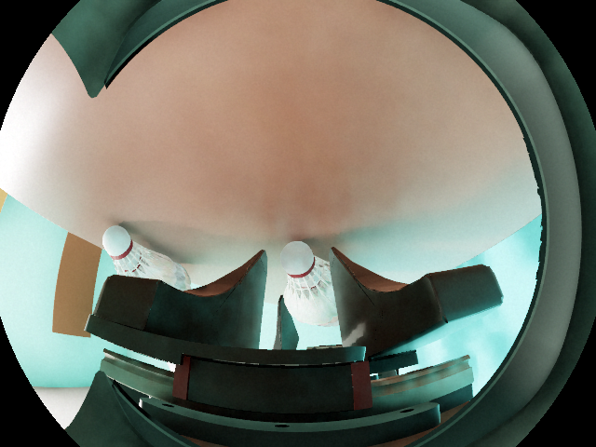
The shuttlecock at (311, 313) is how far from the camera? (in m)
0.162
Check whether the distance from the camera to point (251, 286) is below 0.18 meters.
Yes
